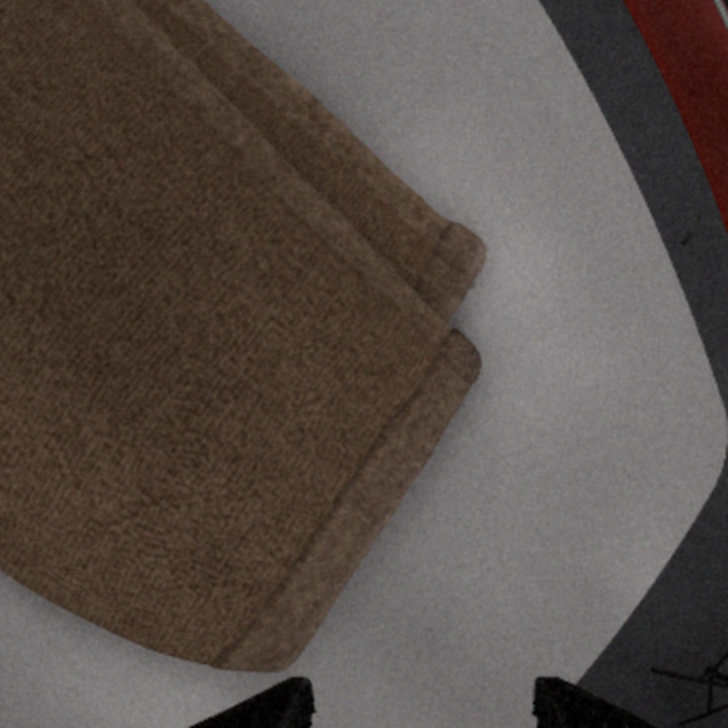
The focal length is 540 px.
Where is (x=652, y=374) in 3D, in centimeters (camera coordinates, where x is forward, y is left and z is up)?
(24.7, -14.6, -0.8)

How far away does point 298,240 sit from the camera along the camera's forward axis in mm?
158

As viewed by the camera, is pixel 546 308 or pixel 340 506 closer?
pixel 340 506

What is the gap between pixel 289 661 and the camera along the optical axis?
14.0 cm

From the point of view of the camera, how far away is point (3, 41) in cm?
11.2

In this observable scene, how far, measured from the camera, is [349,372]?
0.17 meters

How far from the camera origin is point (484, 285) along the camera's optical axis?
198mm

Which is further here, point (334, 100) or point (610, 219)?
point (610, 219)

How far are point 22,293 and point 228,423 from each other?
6.9cm

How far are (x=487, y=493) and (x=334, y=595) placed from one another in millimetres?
84

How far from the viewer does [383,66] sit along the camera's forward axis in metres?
0.17

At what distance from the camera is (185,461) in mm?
146

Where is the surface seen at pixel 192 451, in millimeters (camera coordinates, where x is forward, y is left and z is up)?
(147, 49, -25)

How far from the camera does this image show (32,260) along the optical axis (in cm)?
12.8

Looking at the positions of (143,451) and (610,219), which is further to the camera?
(610,219)

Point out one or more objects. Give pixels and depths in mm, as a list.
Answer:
- long brown towel (20, 260): 126 mm

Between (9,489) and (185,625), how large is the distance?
6.2 centimetres

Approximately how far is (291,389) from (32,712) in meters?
0.15
